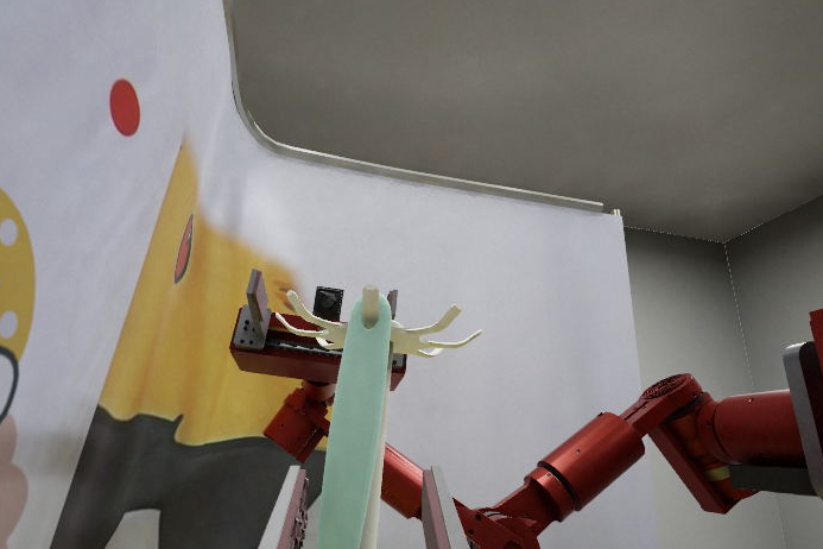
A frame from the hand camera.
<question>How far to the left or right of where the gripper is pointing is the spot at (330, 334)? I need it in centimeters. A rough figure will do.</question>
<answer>2 centimetres left</answer>
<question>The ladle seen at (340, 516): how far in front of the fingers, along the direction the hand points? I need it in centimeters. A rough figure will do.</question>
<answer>1 centimetre</answer>
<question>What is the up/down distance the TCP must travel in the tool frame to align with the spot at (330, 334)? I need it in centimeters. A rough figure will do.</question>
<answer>4 centimetres up</answer>
